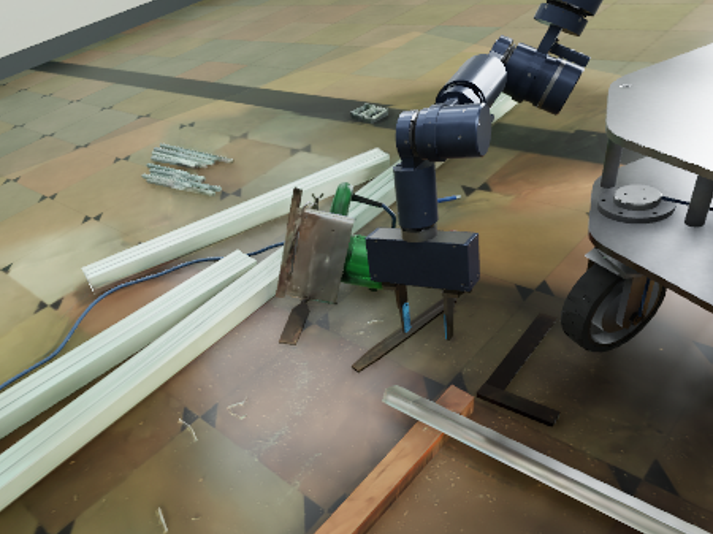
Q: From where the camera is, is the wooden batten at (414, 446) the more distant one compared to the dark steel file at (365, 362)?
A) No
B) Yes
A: A
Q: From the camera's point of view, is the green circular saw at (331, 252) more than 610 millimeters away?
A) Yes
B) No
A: A
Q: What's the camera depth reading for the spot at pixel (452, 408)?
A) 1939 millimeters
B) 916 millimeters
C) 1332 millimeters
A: B
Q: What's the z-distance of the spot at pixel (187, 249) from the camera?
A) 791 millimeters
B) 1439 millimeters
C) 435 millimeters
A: B
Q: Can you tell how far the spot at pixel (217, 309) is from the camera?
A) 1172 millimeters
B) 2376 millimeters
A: A
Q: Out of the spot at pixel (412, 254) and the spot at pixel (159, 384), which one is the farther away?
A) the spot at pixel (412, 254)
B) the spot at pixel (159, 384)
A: B
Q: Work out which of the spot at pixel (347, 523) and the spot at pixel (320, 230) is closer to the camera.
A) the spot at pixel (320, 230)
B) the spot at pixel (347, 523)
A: B
